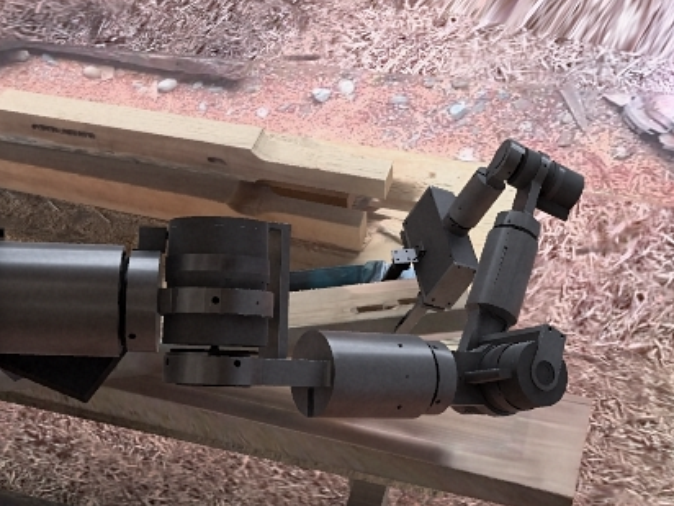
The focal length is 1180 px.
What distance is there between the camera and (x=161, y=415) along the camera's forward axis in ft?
5.75

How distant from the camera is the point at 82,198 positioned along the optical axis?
212.7cm

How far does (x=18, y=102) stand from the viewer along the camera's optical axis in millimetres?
2127

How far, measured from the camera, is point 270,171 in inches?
79.91

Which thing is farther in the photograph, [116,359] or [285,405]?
[285,405]

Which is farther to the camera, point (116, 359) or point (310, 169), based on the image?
point (310, 169)

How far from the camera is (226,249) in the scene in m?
1.21

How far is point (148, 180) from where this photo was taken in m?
2.07

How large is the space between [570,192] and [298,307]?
0.43m

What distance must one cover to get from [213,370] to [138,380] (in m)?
0.59

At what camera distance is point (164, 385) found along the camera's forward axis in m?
1.75

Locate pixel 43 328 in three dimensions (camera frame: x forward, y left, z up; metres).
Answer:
(1.186, 0.299, -0.077)

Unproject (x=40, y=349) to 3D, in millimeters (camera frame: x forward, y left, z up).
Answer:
(1208, 308, -100)

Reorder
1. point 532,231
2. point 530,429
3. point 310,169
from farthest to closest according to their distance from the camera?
point 310,169
point 530,429
point 532,231

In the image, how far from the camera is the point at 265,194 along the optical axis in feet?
6.69

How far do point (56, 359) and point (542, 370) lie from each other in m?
0.56

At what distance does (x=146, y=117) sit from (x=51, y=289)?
3.103ft

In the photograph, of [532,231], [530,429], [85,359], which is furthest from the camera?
[530,429]

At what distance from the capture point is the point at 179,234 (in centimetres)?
122.2

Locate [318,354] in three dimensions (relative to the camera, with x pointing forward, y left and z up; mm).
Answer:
(1302, 21, -112)

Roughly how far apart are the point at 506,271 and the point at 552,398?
203 millimetres

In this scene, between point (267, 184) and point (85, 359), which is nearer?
point (85, 359)

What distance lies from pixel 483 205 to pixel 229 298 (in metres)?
0.55
